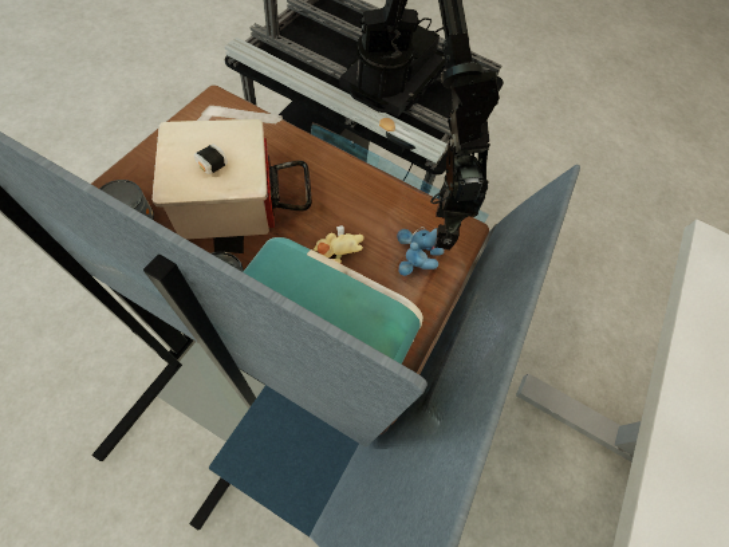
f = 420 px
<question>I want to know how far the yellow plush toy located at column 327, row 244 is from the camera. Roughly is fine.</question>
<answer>around 25 inches</answer>
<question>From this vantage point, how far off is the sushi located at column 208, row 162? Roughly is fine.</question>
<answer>around 22 inches</answer>
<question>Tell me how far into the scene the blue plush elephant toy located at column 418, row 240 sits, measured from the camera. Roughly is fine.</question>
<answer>around 26 inches</answer>
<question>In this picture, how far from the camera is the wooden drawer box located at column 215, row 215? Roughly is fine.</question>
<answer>around 24 inches</answer>
